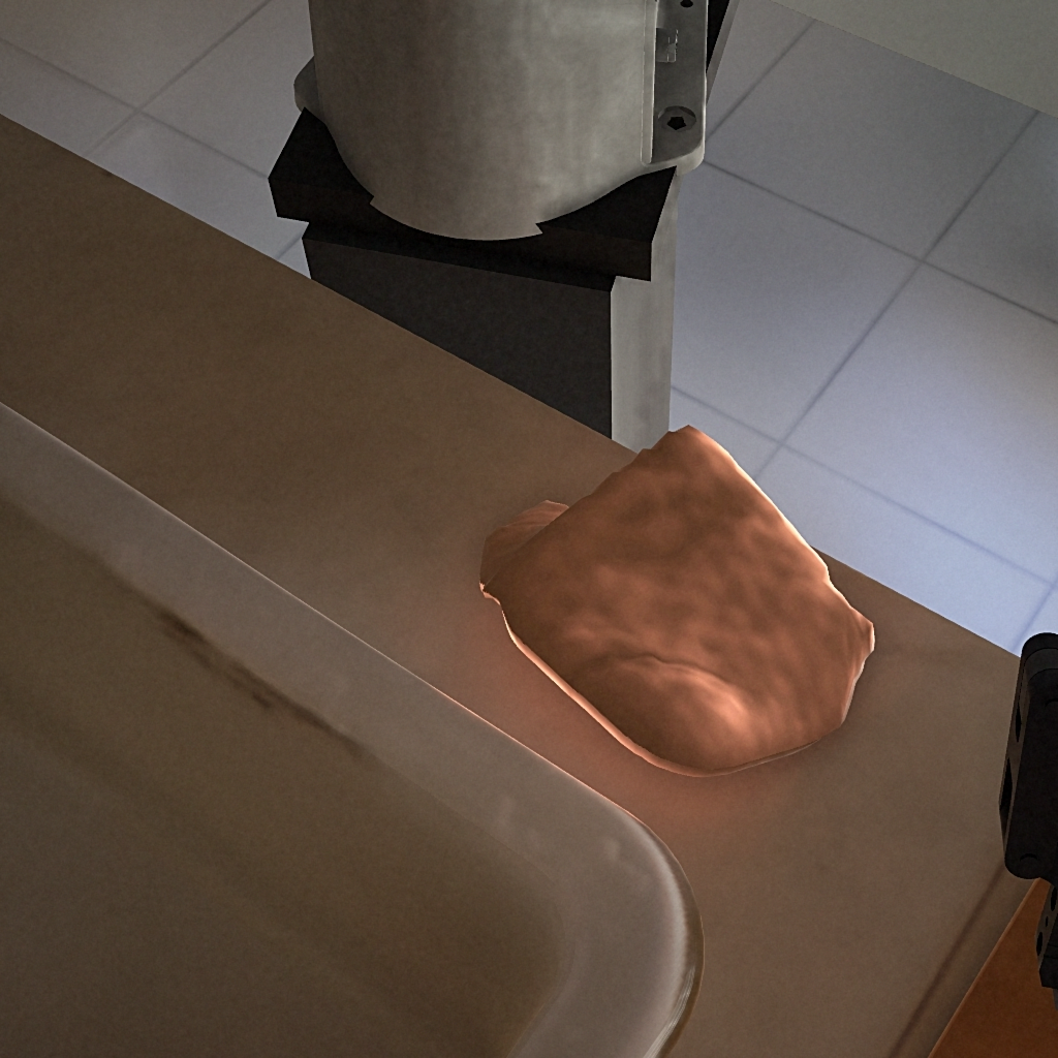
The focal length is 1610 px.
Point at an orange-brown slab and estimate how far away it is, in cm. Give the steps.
Position in the image: (671, 656)
Edges: (580, 499), (797, 752)
Size in pixels = sqrt((797 - 580)^2 + (752 - 499)^2) = 333 px
Actual size ≈ 11.3 cm
Distance = focal length * actual size / size in pixels = 1610 * 11.3 / 333 = 54.6 cm
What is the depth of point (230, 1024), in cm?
61.6
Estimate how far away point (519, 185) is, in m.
0.66
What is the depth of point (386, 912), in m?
0.58
